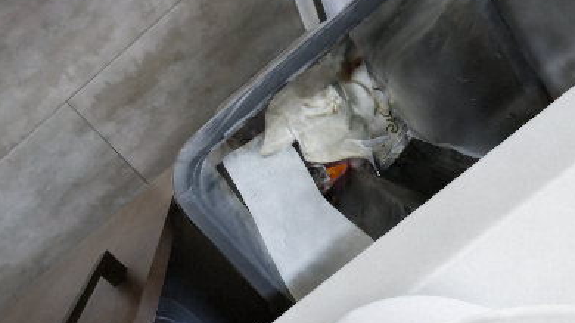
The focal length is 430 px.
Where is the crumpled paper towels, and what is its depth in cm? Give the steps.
Location: (323, 121)
Opposite edges: (322, 163), (335, 75)
Apparent span = sqrt((335 - 322)**2 + (163 - 75)**2) = 89 px
Actual span ~ 12.8 cm
Depth = focal length * actual span / apparent span = 430 * 12.8 / 89 = 61.8 cm
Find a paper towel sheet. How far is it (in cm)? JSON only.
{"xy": [298, 264], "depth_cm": 57.5}
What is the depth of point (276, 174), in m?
0.627
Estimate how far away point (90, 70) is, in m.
0.921
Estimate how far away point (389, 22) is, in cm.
53.4
